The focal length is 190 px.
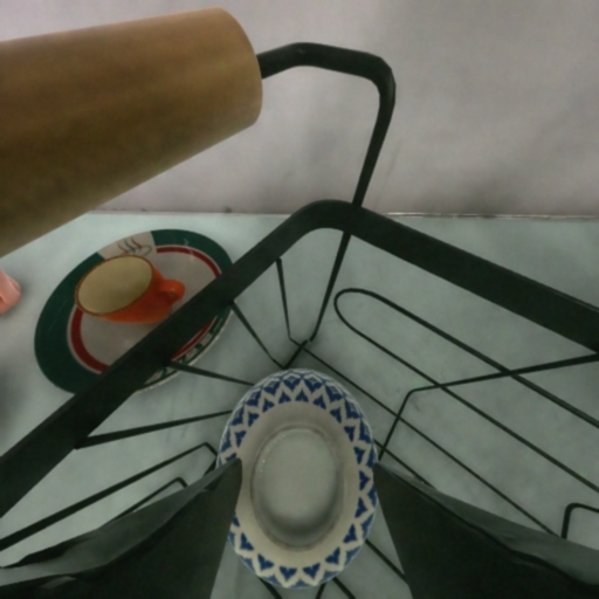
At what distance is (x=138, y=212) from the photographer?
12.93 inches

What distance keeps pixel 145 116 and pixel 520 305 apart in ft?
0.385

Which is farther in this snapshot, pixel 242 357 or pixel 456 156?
pixel 456 156

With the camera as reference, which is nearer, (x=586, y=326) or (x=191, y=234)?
(x=586, y=326)

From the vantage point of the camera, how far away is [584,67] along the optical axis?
0.615 feet

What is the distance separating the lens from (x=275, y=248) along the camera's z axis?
77 millimetres

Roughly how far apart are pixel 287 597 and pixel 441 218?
1.561 feet

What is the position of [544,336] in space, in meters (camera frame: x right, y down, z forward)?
(0.280, 0.042, 0.216)

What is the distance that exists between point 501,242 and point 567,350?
15.9 cm

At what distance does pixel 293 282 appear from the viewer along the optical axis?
246 millimetres

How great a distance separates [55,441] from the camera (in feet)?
0.150

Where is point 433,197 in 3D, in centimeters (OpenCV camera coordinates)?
(21.9, -16.7, 30.9)

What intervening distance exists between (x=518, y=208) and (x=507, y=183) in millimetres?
77

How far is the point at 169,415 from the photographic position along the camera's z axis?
0.176 m

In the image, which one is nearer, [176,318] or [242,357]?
[176,318]

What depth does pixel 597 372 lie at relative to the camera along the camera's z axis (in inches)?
7.82

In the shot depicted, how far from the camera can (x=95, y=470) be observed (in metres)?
0.158
